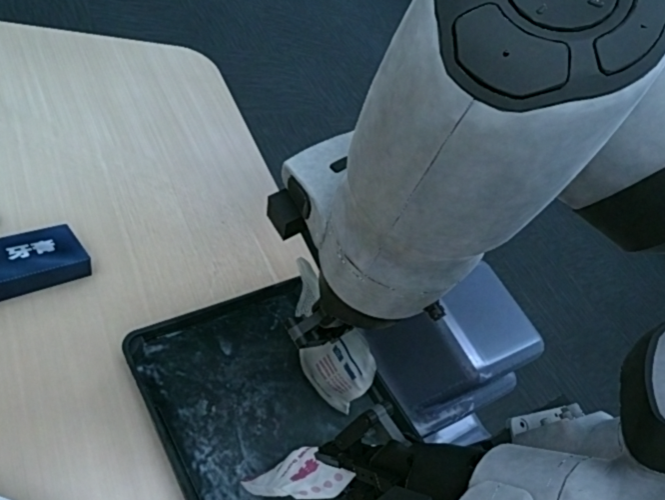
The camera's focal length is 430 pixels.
Prompt: From where this photo was taken, how far away is the dark blue box at (31,256)?
a: 33.2 inches
b: 8.1 inches
c: 16.4 inches
Response: c

Prompt: Going by depth from the camera, is point (511,289) the nearer one relative to point (629,446)?
a: No
b: Yes
Response: a

Prompt: How far into the scene is point (266,410), counting from the camera?
a: 93.8 inches
b: 31.9 inches
c: 54.7 inches
d: 18.6 inches
Response: d

Prompt: Which one's further back, point (558,372) or point (15,378)?
a: point (558,372)
b: point (15,378)
Response: a

Prompt: Point (181,405) is how far from the camera?
a: 8.1 inches
b: 72.8 inches
c: 35.0 inches
d: 16.8 inches
Response: d

Prompt: Point (380,253): less than 5 inches from camera?
a: No
b: Yes
Response: a

Prompt: Find the distance between point (380,253) and point (181,405).
a: 12.8 inches
b: 22.6 inches
Response: a

